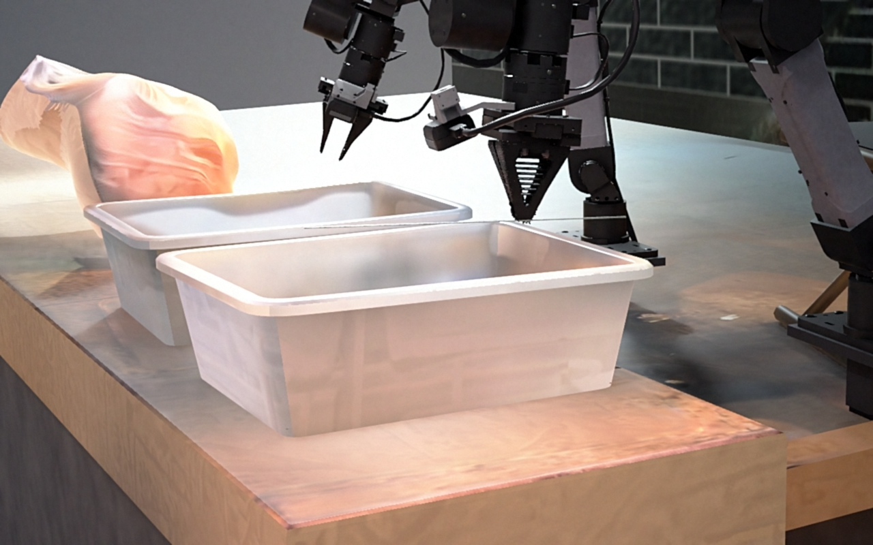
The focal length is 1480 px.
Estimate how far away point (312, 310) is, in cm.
126.4
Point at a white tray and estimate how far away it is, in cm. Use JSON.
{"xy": [452, 285], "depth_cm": 131.9}
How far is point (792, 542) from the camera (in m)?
1.48
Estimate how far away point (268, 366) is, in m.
1.30
